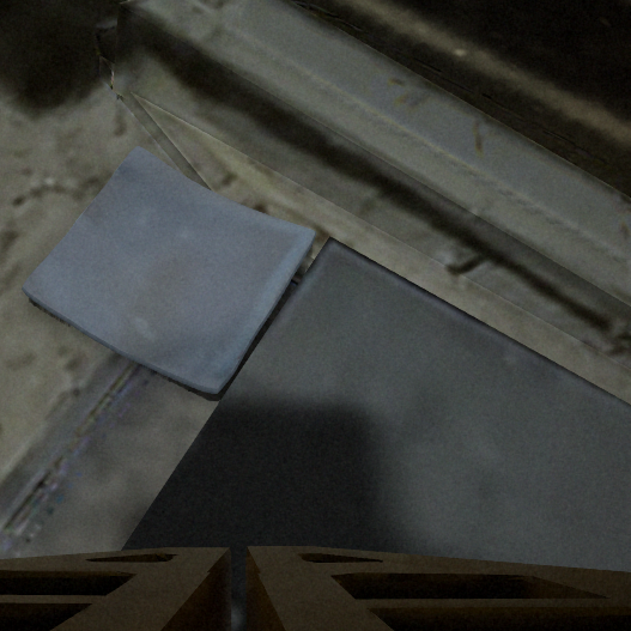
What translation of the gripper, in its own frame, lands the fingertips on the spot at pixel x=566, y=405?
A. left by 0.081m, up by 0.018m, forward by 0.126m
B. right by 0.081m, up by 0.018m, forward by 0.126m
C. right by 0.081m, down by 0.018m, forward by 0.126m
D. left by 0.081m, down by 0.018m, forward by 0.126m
C

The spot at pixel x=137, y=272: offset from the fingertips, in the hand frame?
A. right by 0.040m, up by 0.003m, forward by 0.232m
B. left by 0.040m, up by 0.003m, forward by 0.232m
B

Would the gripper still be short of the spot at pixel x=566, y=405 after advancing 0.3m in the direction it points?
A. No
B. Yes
A

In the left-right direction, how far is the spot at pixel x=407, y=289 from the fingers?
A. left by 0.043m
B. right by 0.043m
B

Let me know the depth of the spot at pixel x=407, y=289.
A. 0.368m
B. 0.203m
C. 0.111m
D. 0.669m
B

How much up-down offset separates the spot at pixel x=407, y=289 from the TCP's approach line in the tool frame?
up by 0.009m

